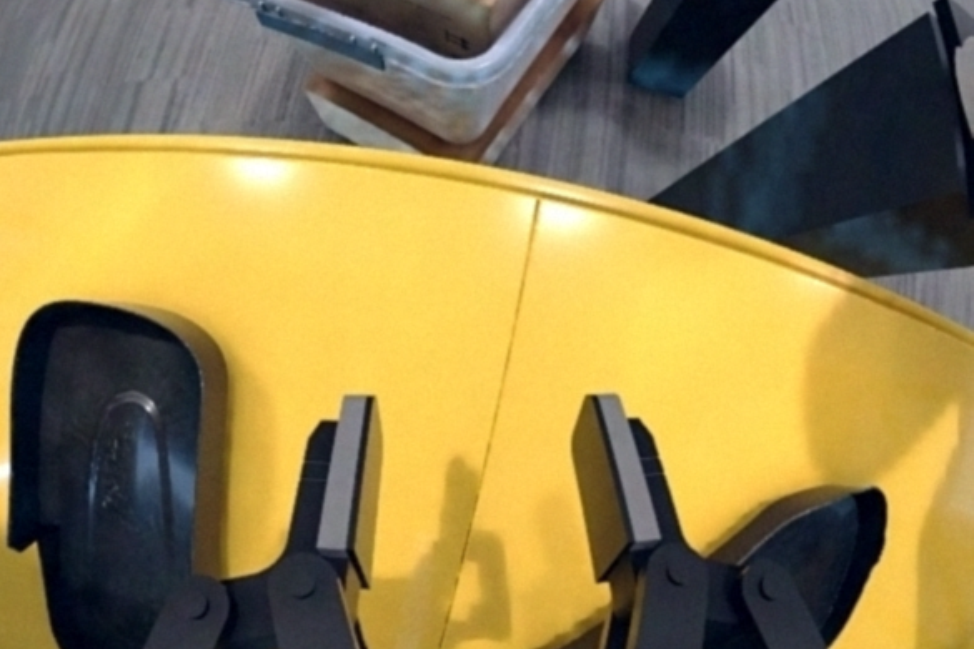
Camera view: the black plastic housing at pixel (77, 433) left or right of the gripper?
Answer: left
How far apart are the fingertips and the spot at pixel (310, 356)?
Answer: 15.9 centimeters
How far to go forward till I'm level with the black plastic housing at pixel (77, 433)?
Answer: 7.6 centimeters
